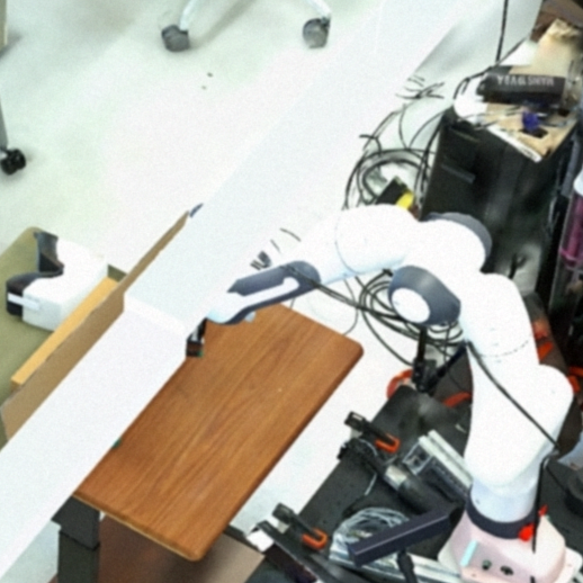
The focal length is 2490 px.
the point at (513, 546) camera range: 4.29 metres
farther from camera (the point at (122, 527) vs the point at (418, 535)): the point at (122, 527)
camera-to-pink cylinder at (582, 243) distance: 5.28 metres
lens-to-point at (54, 239) distance: 4.90 metres
the point at (430, 199) camera range: 5.67 metres
depth at the point at (5, 45): 6.27 metres
